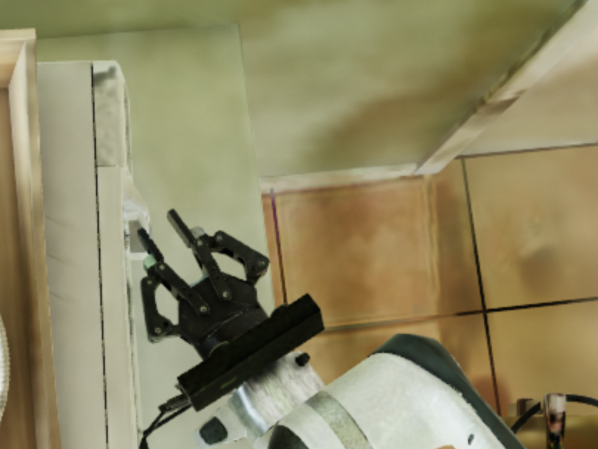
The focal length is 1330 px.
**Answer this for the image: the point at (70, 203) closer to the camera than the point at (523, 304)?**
yep

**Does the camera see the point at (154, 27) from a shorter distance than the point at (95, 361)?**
nope

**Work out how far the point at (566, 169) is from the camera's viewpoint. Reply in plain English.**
2.47m or so.

